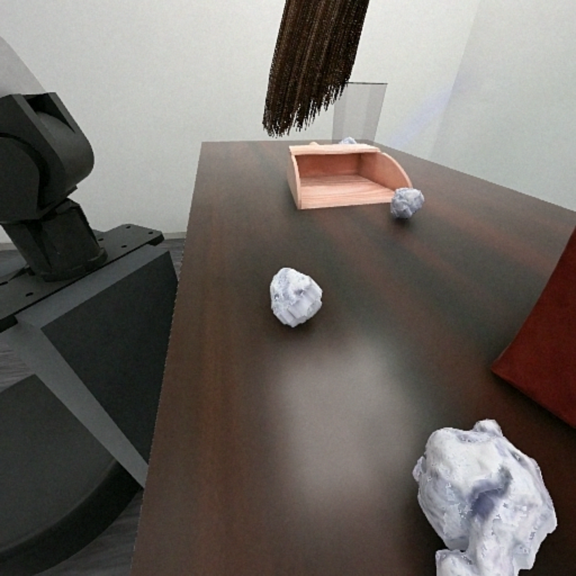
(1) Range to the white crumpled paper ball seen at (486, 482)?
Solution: 8.9 cm.
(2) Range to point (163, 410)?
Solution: 15.7 cm.
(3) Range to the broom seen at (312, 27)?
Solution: 20.3 cm.
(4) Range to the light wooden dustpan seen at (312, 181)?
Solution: 52.1 cm.
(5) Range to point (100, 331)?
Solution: 25.9 cm.
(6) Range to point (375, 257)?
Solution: 30.3 cm.
